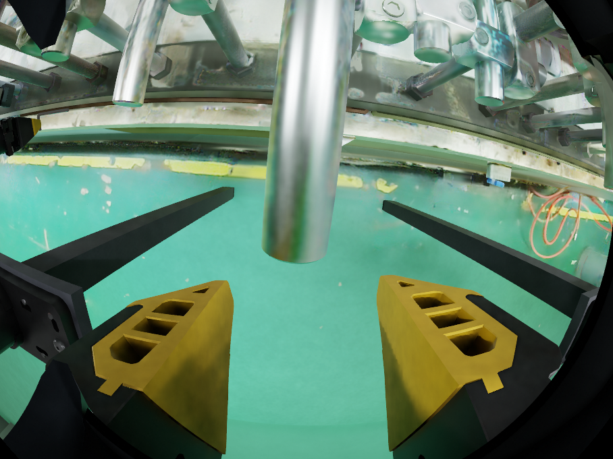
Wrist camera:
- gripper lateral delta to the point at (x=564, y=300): Right: 34.8 cm.
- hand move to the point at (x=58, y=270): Left: 22.6 cm; down: 6.3 cm; forward: 4.7 cm.
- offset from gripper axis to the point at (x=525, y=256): Right: 37.3 cm; down: 15.4 cm.
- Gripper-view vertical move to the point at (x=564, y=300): Down.
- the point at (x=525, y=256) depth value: 31.6 cm.
